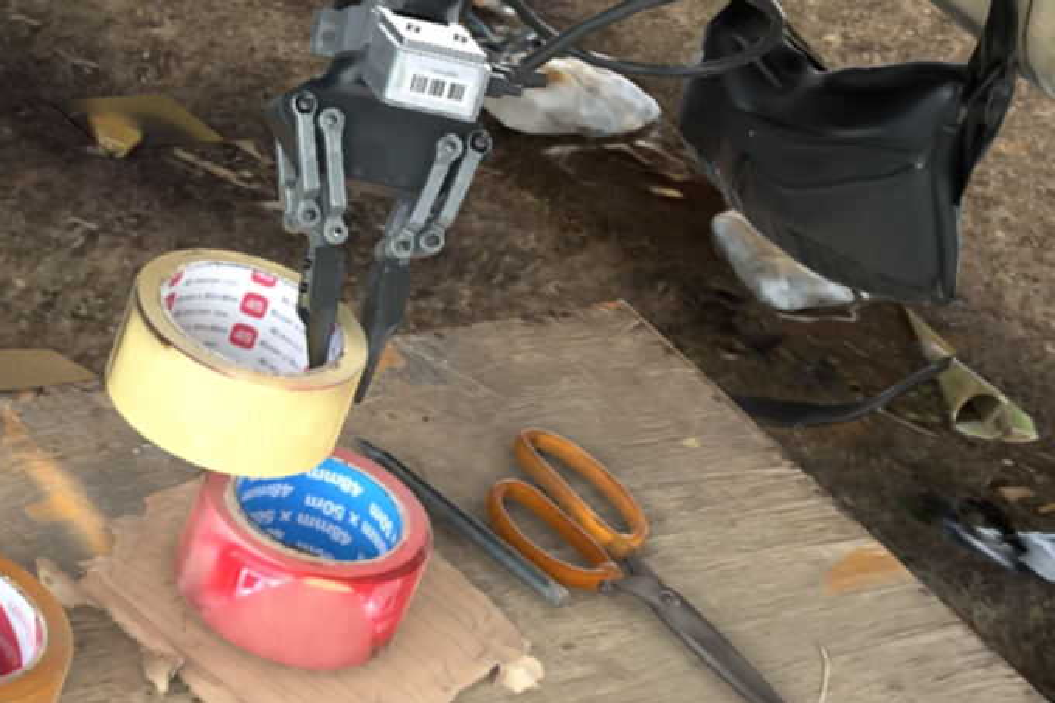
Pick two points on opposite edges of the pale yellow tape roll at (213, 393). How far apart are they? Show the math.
Real size ≈ 9.9 cm
Opposite edges: (121, 325), (350, 402)
Size in the image = √((350 - 121)² + (402 - 325)²) = 242 px
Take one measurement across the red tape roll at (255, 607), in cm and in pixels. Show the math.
Real size ≈ 10.0 cm
Opposite edges: (192, 505), (410, 597)
Size in the image = √((410 - 192)² + (597 - 505)²) = 237 px
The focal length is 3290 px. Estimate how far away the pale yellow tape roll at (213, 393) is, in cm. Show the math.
Distance = focal length · real size / size in the image = 3290 · 9.9 / 242 = 134.6 cm
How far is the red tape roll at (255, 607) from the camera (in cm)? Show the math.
Distance = focal length · real size / size in the image = 3290 · 10.0 / 237 = 138.8 cm
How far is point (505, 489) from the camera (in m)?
1.54
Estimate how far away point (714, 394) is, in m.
1.68
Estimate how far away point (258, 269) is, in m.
1.39
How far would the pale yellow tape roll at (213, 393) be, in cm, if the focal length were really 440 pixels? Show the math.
Distance = focal length · real size / size in the image = 440 · 9.9 / 242 = 18.0 cm
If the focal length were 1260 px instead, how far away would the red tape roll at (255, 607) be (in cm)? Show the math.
Distance = focal length · real size / size in the image = 1260 · 10.0 / 237 = 53.2 cm
